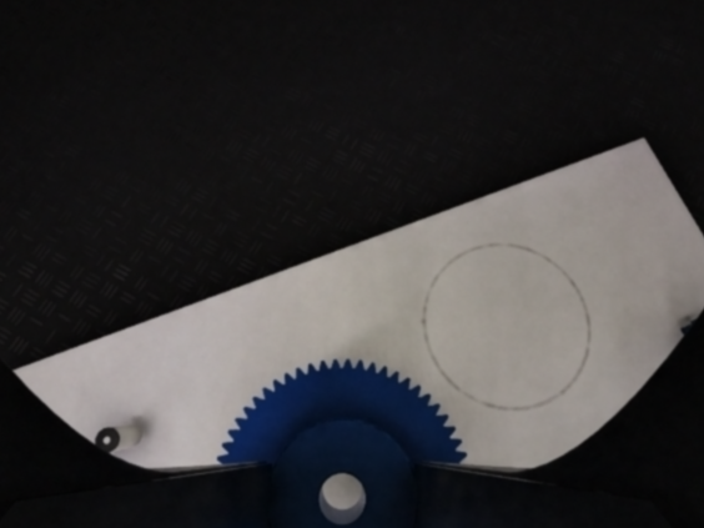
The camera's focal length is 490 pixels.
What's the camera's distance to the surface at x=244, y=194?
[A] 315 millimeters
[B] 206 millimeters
B

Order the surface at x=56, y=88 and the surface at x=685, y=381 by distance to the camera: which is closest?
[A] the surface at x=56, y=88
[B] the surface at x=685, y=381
B

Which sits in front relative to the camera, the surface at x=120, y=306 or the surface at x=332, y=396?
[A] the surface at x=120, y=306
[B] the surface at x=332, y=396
B

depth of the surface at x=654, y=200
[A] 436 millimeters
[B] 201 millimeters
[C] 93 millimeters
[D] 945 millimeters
B

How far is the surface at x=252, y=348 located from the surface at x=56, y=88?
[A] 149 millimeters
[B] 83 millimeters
A

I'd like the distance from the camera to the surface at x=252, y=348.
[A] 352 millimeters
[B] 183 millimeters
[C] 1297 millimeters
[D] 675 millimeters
B

